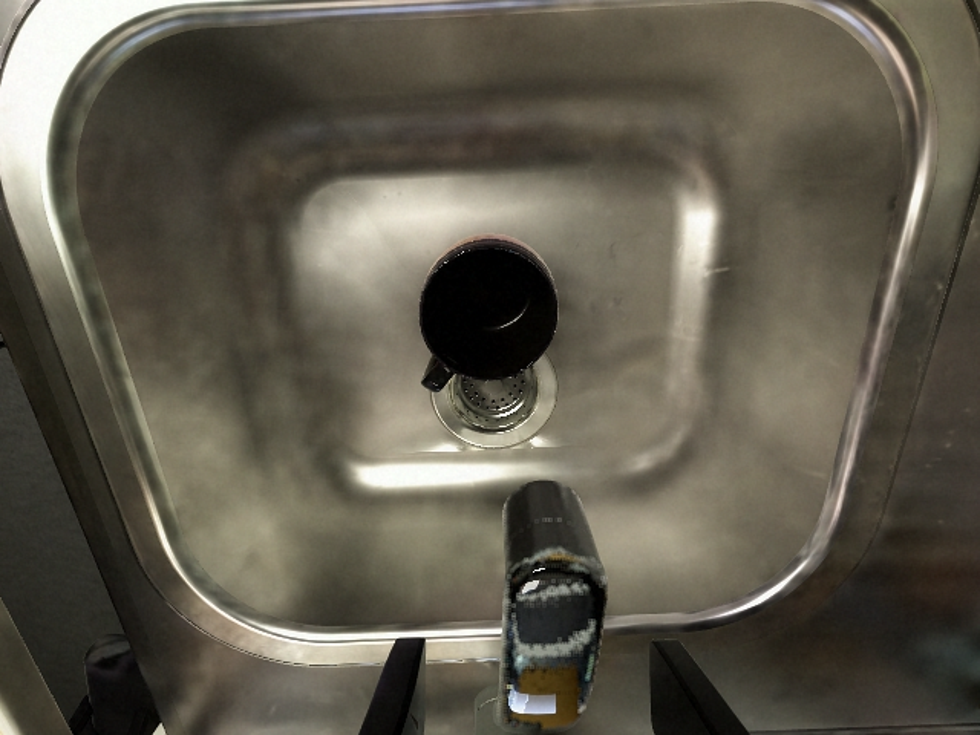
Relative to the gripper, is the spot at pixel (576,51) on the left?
No
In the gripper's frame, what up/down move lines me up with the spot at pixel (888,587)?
Down: 6.1 centimeters
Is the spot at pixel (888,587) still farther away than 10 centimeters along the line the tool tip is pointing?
Yes
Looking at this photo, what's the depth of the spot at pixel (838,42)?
18.9 centimeters
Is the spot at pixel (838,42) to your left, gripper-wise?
No
